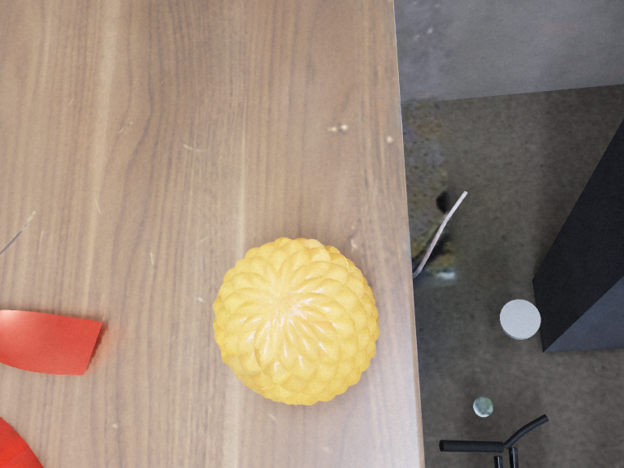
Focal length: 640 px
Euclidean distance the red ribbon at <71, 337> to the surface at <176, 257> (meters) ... 0.084
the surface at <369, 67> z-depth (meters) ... 0.454
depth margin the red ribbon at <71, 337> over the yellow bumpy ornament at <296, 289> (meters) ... 0.108
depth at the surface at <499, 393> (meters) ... 1.187
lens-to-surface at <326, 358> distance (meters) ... 0.305
